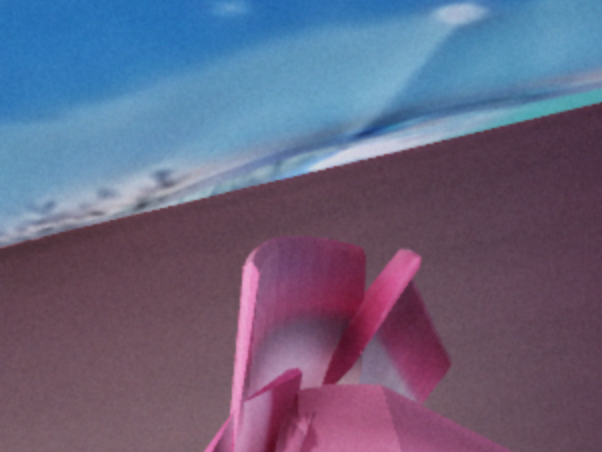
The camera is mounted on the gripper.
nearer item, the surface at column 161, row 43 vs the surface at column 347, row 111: The surface at column 161, row 43.
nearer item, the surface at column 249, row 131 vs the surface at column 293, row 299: The surface at column 293, row 299.
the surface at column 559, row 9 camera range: 0.49 m.
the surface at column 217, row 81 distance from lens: 0.50 m.
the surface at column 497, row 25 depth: 0.49 m.
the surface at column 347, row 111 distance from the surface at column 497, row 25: 0.08 m.
